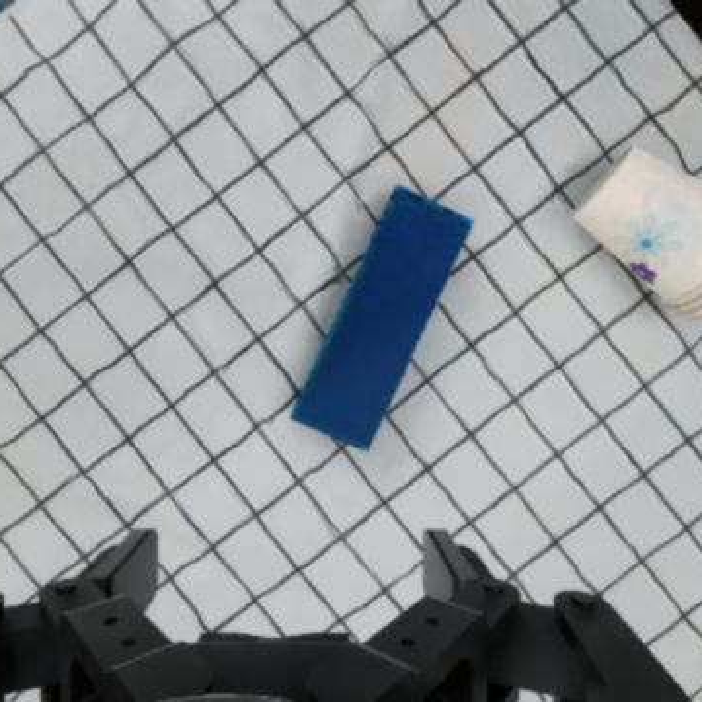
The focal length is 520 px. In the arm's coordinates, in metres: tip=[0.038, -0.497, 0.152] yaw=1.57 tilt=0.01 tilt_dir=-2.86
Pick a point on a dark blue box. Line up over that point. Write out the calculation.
Dark blue box: pixel (379, 293)
Going straight down, the gripper lands at: (305, 443)
Gap right in the picture ~ 0.046 m
Gap up in the picture ~ 0.100 m
Picture right, in the arm's axes = (cos(yaw), sin(yaw)) = (cos(1.57), sin(1.57)) = (0.001, 1.000)
Picture up, in the arm's axes = (-sin(yaw), cos(yaw)) = (-1.000, 0.001)
Move = gap right * picture right + gap up * picture up = 0.046 * (0.001, 1.000) + 0.100 * (-1.000, 0.001) = (-0.100, 0.046) m
Goal = tip + move = (0.038, -0.497) + (-0.100, 0.046) = (-0.062, -0.451) m
Distance to move = sqrt((-0.100)**2 + 0.046**2) = 0.110 m
Lined up already (within 0.02 m)? 0.110 >= 0.02, so no
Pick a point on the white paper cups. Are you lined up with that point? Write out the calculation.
White paper cups: pixel (663, 213)
Going straight down, the gripper lands at: (305, 443)
Gap right in the picture ~ 0.206 m
Gap up in the picture ~ 0.143 m
Picture right, in the arm's axes = (cos(yaw), sin(yaw)) = (cos(1.57), sin(1.57)) = (0.001, 1.000)
Picture up, in the arm's axes = (-sin(yaw), cos(yaw)) = (-1.000, 0.001)
Move = gap right * picture right + gap up * picture up = 0.206 * (0.001, 1.000) + 0.143 * (-1.000, 0.001) = (-0.143, 0.206) m
Goal = tip + move = (0.038, -0.497) + (-0.143, 0.206) = (-0.105, -0.291) m
Distance to move = sqrt((-0.143)**2 + 0.206**2) = 0.251 m
Lined up (within 0.02 m)? 0.251 >= 0.02, so no
